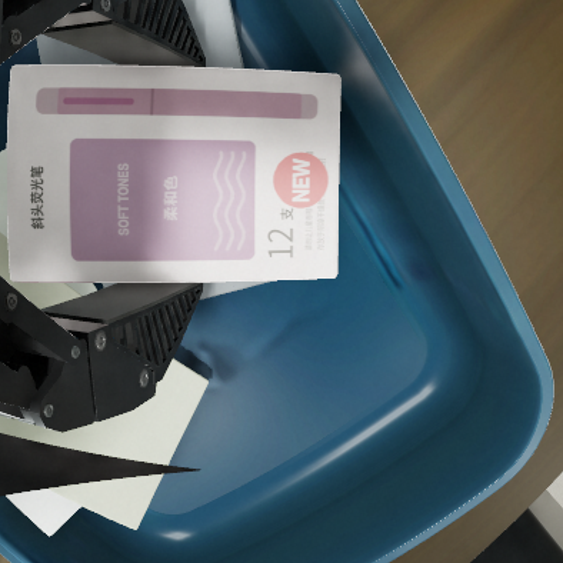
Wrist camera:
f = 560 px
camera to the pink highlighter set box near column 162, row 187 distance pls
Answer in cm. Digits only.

19

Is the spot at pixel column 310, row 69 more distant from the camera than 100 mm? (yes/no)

yes

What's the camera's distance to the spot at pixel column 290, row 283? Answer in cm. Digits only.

26

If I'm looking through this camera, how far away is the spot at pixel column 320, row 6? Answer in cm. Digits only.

17

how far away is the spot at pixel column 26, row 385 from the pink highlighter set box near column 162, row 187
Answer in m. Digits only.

0.09

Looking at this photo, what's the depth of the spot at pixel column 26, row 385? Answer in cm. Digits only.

12

